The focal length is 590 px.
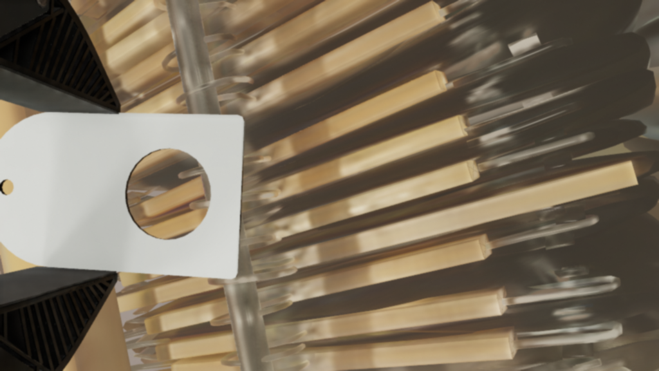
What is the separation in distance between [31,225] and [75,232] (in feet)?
0.052

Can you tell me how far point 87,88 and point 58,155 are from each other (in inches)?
1.35

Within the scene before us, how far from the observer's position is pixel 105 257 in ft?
0.610

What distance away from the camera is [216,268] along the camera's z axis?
0.180 metres

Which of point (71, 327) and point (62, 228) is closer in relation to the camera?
point (71, 327)

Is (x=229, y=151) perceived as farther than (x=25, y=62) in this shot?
Yes

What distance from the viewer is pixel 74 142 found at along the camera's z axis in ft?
0.619

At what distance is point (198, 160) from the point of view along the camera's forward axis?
0.182 metres

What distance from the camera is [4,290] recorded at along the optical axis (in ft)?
0.477

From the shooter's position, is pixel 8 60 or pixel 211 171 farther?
pixel 211 171

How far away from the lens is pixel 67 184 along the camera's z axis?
189 millimetres

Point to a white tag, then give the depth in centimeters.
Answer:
(101, 151), 18.7 centimeters

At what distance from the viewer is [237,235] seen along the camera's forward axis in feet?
0.587

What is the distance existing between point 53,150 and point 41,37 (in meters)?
0.055

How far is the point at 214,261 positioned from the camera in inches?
7.08

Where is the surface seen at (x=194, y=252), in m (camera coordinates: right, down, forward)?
(-0.041, 0.020, 0.181)

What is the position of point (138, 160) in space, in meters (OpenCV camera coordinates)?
(-0.060, -0.008, 0.185)

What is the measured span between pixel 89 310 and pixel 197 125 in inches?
2.47
